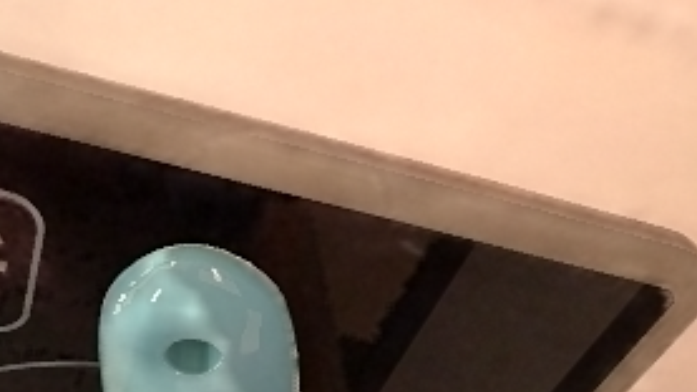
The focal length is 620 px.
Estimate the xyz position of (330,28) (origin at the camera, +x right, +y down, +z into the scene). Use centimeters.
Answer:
(-0.3, -2.2, 8.0)

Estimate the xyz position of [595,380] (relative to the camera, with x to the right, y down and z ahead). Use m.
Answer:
(0.041, 0.032, 0.126)

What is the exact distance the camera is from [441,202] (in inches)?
3.73

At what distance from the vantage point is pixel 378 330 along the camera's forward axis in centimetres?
10.9

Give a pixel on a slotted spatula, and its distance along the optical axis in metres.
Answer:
[179,355], 0.054 metres

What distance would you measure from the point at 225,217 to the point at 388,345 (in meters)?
0.039

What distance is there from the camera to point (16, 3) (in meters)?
0.069

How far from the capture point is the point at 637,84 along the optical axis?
0.094 meters

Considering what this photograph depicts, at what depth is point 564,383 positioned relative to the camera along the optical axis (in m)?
0.125

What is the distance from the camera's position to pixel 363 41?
8.2cm

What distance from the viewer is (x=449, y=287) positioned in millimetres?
106

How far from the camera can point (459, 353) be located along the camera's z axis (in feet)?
0.380

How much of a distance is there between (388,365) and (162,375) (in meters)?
0.067
